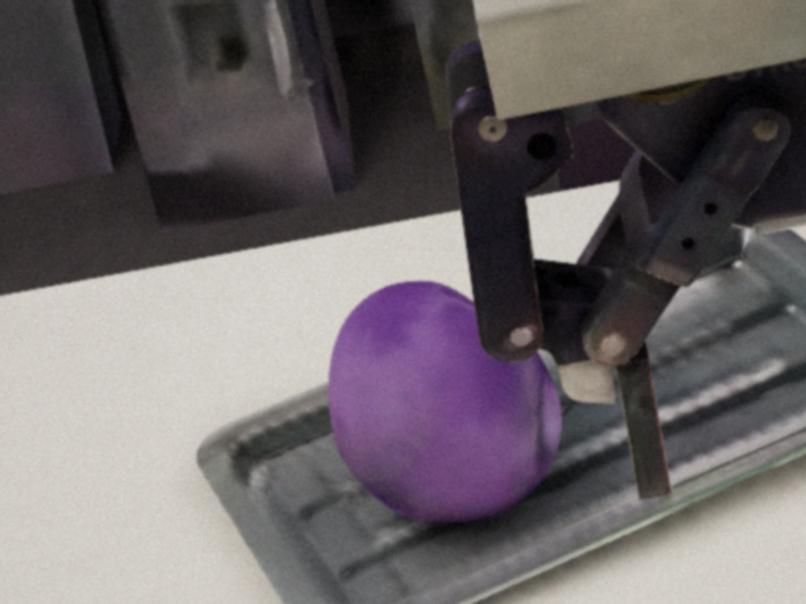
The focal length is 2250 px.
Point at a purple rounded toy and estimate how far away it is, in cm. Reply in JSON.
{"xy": [405, 408], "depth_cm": 68.1}
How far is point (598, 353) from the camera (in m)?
0.454
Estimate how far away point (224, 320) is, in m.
0.866
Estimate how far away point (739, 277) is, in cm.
81.0
